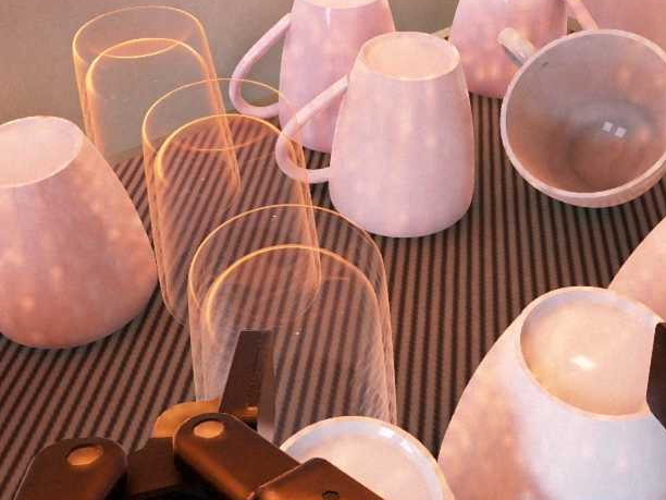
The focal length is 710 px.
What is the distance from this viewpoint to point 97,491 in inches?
3.91

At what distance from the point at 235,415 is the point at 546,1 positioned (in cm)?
38.2

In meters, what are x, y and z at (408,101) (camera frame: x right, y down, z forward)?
(0.035, -0.068, 0.323)

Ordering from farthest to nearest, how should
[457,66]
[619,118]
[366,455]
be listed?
[619,118]
[457,66]
[366,455]

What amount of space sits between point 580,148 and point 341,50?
14.0cm

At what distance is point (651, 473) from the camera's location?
0.20 meters

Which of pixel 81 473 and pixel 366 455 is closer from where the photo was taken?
pixel 81 473

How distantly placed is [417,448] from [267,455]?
83 mm

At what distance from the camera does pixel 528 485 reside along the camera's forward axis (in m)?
0.21

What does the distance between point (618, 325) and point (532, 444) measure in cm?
4.6

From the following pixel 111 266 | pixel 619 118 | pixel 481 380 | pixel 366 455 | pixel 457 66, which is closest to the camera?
pixel 366 455

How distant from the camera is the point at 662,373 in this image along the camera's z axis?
15.4 centimetres

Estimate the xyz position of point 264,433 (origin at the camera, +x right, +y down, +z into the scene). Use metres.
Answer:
(-0.013, 0.035, 0.134)

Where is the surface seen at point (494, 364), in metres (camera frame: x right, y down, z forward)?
(0.050, 0.035, 0.218)

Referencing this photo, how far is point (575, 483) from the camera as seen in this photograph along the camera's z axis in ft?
0.66

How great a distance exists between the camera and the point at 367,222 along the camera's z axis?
363mm

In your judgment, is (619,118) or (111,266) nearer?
(111,266)

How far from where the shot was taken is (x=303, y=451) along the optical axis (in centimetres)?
18.4

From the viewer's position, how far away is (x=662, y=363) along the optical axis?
0.15 m

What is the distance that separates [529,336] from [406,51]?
0.592ft

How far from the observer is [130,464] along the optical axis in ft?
0.37

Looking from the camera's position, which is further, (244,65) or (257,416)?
(244,65)
